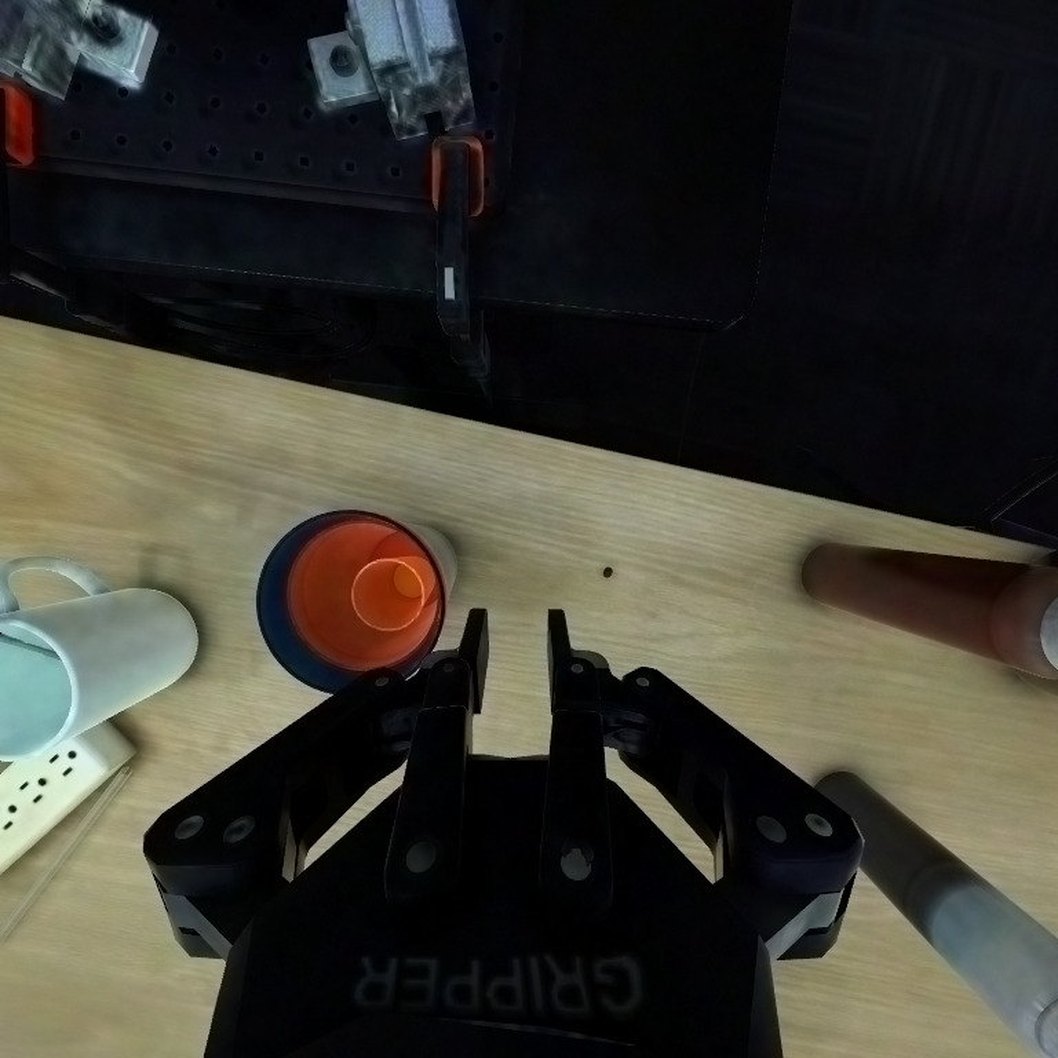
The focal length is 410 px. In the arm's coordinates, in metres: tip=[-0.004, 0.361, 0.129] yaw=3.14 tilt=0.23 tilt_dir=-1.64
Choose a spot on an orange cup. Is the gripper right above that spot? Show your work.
Orange cup: at (396, 591)
Going straight down, the gripper lands at: (520, 572)
Offset right in the picture ≈ -0.084 m
Offset up in the picture ≈ -0.008 m
Picture right, in the arm's axes = (cos(yaw), sin(yaw)) = (cos(3.14), sin(3.14)) = (-1.000, 0.002)
Picture up, in the arm's axes = (-sin(yaw), cos(yaw)) = (-0.002, -1.000)
Move = offset right × picture right + offset up × picture up = -0.084 × (-1.000, 0.002) + (-0.008) × (-0.002, -1.000) = (0.084, 0.008) m
Goal = tip + move = (-0.004, 0.361) + (0.084, 0.008) = (0.080, 0.369) m
Length of the move = √(0.084² + 0.008²) = 0.084 m
Lined up (within 0.02 m)? 0.084 ≥ 0.02, so no
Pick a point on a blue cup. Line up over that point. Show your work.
Blue cup: at (274, 582)
Going straight down, the gripper lands at: (520, 572)
Offset right in the picture ≈ -0.115 m
Offset up in the picture ≈ 0.015 m, ignoring height (the point only appears below the landing spot because of the viewpoint)
Picture right, in the arm's axes = (cos(yaw), sin(yaw)) = (cos(3.14), sin(3.14)) = (-1.000, 0.002)
Picture up, in the arm's axes = (-sin(yaw), cos(yaw)) = (-0.002, -1.000)
Move = offset right × picture right + offset up × picture up = -0.115 × (-1.000, 0.002) + 0.015 × (-0.002, -1.000) = (0.115, -0.015) m
Goal = tip + move = (-0.004, 0.361) + (0.115, -0.015) = (0.111, 0.346) m
Length of the move = √(0.115² + (-0.015)²) = 0.116 m
Lined up before the move (within 0.02 m)? 0.116 ≥ 0.02, so no
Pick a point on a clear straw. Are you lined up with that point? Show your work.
Clear straw: at (86, 823)
Going straight down, the gripper lands at: (520, 572)
Offset right in the picture ≈ -0.324 m
Offset up in the picture ≈ -0.187 m
Picture right, in the arm's axes = (cos(yaw), sin(yaw)) = (cos(3.14), sin(3.14)) = (-1.000, 0.002)
Picture up, in the arm's axes = (-sin(yaw), cos(yaw)) = (-0.002, -1.000)
Move = offset right × picture right + offset up × picture up = -0.324 × (-1.000, 0.002) + (-0.187) × (-0.002, -1.000) = (0.324, 0.186) m
Goal = tip + move = (-0.004, 0.361) + (0.324, 0.186) = (0.320, 0.547) m
Length of the move = √(0.324² + 0.186²) = 0.374 m
Lined up (within 0.02 m)? 0.374 ≥ 0.02, so no
